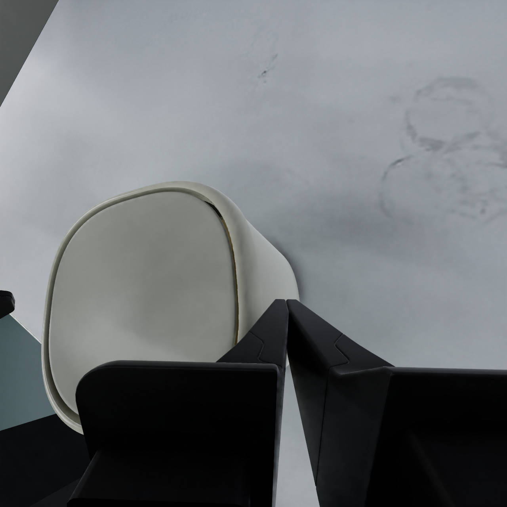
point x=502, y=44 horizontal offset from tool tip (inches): right by 7.5
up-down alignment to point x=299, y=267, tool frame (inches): down by 1.3
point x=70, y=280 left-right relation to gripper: left
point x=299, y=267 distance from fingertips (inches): 5.7
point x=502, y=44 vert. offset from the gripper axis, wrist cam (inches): up by 5.9
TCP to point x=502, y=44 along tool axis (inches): 7.2
